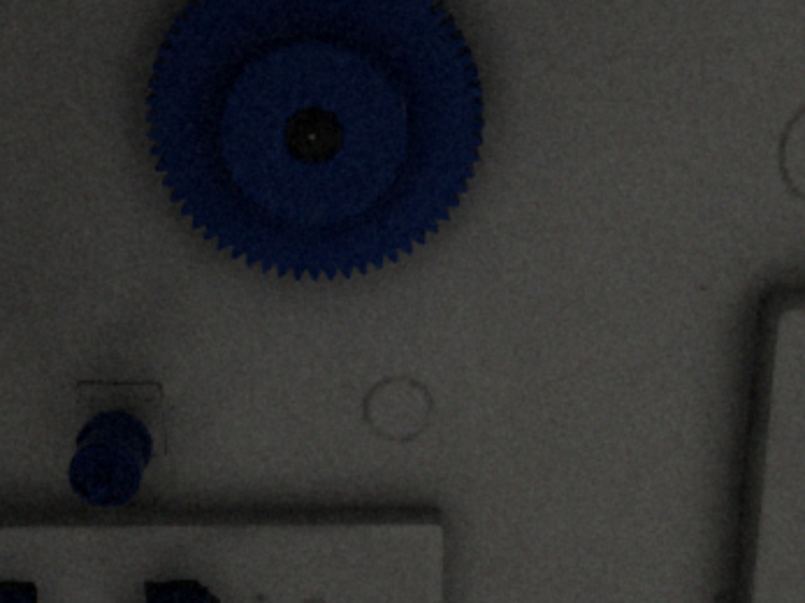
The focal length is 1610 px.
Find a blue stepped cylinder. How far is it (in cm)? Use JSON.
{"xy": [112, 467], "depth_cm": 30.7}
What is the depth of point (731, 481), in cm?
33.7
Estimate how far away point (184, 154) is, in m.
0.300
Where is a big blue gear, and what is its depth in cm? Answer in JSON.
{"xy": [328, 61], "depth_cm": 28.3}
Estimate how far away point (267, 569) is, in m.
0.335
